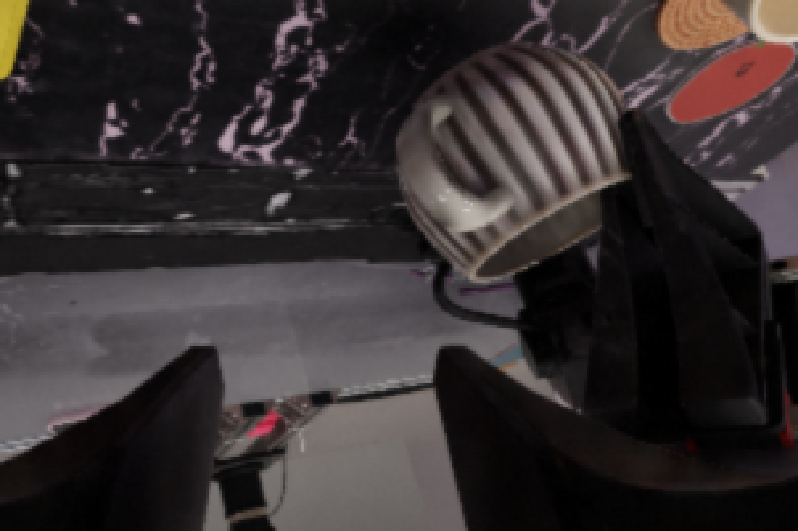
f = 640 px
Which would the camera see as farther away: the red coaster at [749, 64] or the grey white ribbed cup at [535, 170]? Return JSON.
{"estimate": "red coaster"}
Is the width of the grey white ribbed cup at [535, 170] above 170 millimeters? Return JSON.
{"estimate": false}
